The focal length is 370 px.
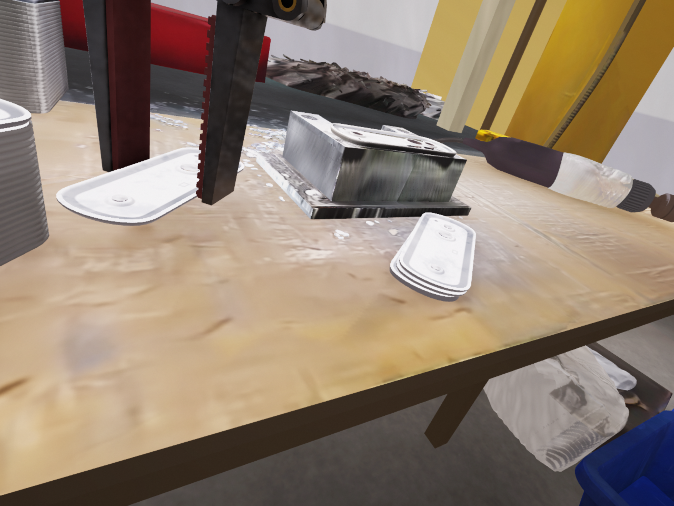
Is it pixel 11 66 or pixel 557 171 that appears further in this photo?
pixel 557 171

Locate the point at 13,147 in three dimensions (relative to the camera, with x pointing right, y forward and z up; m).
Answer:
(-0.102, 0.116, 0.033)

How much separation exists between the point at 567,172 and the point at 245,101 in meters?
0.432

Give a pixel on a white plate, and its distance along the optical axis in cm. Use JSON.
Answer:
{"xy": [140, 182], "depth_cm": 15.9}

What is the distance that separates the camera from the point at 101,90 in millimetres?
147

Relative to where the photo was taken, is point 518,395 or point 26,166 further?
point 518,395

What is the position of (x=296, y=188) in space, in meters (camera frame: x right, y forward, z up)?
(-0.026, 0.233, 0.040)

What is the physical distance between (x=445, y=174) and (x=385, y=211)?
0.201 feet

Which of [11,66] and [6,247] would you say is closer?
[6,247]

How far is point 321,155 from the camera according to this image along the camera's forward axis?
0.235m

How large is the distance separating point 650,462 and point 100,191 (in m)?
1.008

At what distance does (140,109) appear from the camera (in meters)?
0.163

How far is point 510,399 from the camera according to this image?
989 mm

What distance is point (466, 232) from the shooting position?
0.810ft

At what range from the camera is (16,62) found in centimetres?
23.3

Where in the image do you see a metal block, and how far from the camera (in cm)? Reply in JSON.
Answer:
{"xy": [397, 156], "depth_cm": 23.8}

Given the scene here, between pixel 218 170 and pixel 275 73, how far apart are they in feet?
2.306

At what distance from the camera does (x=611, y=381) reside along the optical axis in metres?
0.906

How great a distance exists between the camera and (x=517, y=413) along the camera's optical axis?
973 millimetres
